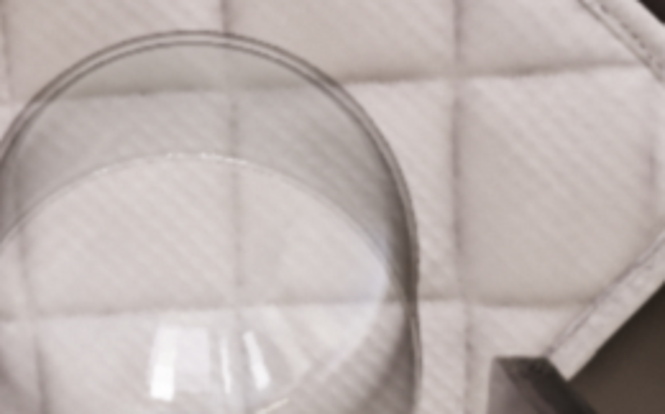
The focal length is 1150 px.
Input: Can you estimate how far the clear stemless glass seen at (175,200) is from the spot at (274,1), in centimeters?
Output: 5.1 centimeters
Input: I need to know: is the clear stemless glass seen at (175,200) over 20 centimeters from the camera?
Output: yes
Input: need distance the spot at (3,108) to the spot at (47,47)
I need it in centimeters.
Output: 1.9 centimeters
Input: At what distance from the camera does the spot at (3,108) appear, in centimeters?
Output: 26.4 centimeters
Input: Depth of the spot at (85,19) from the viewer, in centimeters?
Output: 25.9 centimeters
Input: How far do you reckon the spot at (34,26) is from the spot at (610,192), in centimeters?
Output: 14.0 centimeters
Input: Say the depth of the spot at (274,1). I need it in centimeters.
Output: 26.3 centimeters
